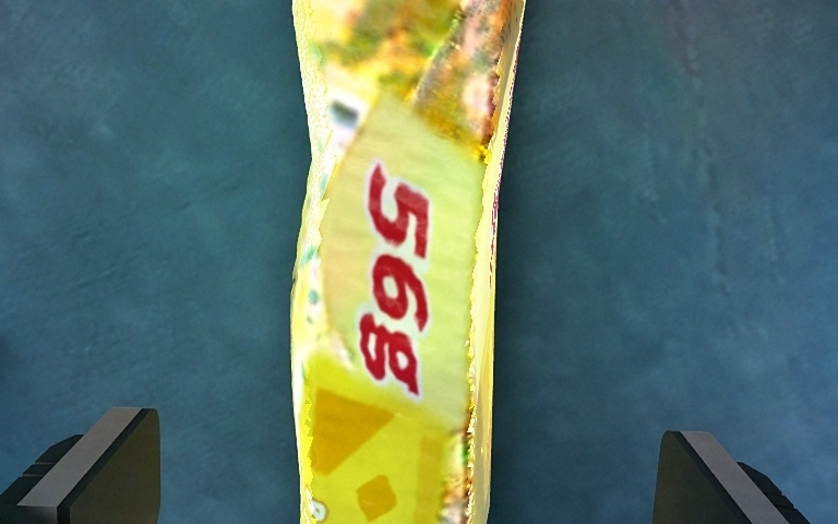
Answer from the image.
Prompt: For the fingertips to meet pixel [468, 252], what sideways, vertical and forward/back shift is required? Give it in centimetres. Return JSON. Use signs: + is right and down and forward.
Response: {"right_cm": 1.3, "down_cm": -2.8, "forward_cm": 4.6}

Prompt: What lateral correction lines the TCP up with pixel [290, 283]? Give it in centimetres. Return JSON. Count right as positive.
Response: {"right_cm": -3.5}

Prompt: In this image, is pixel [598, 221] less than 8.1 centimetres from the tips of the fingers? Return JSON.
Response: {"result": false}

Prompt: In this picture, how far from the camera is pixel [290, 283]? Give it in centimetres. Return JSON.
Response: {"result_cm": 24.6}

Prompt: In the gripper frame, where vertically is pixel [290, 283] compared with the gripper's line of pointing? Give it in centimetres. Return JSON. Use signs: + is down.
Response: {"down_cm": -0.9}

